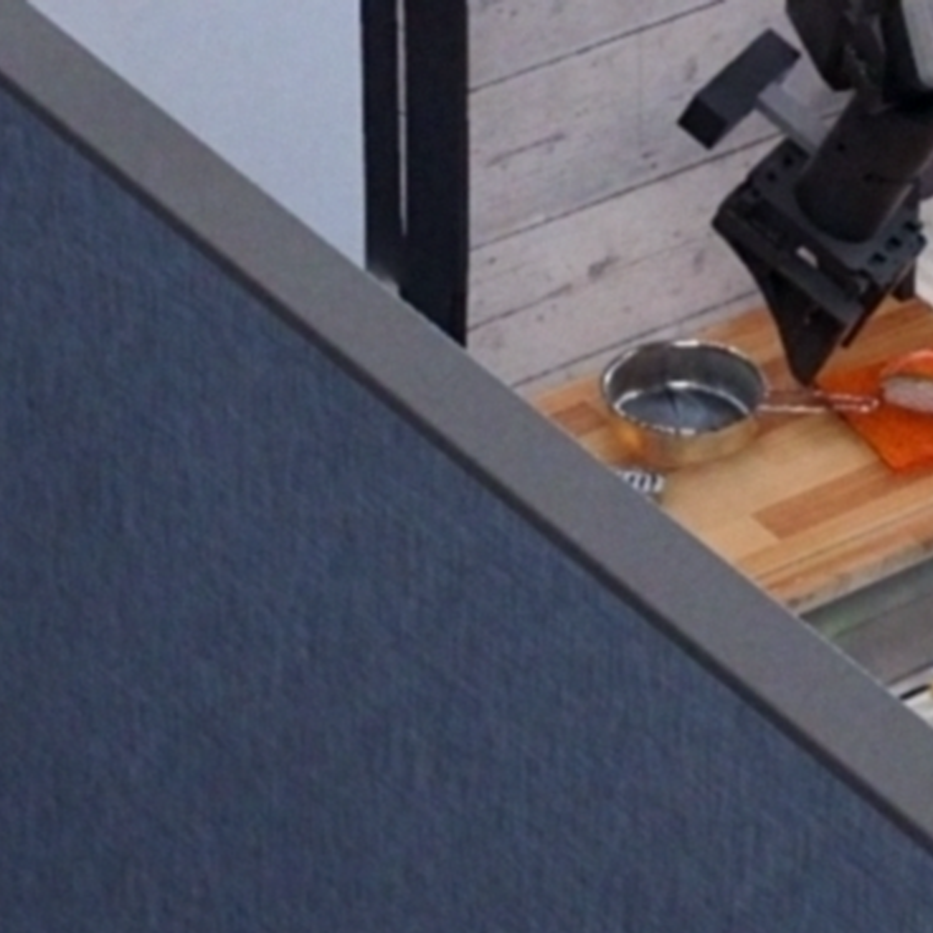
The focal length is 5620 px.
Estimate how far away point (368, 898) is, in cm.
321.2
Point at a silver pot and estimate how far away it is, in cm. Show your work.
Position in the image: (660, 419)
Endpoints: (605, 403), (874, 403)
Span in pixels = 874 - 605 = 269 px
Physical span ~ 16.3 cm
Distance from the camera = focal length * physical span / span in pixels = 5620 * 16.3 / 269 = 340.5 cm
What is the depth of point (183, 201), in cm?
308.5
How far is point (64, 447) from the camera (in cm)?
331.3
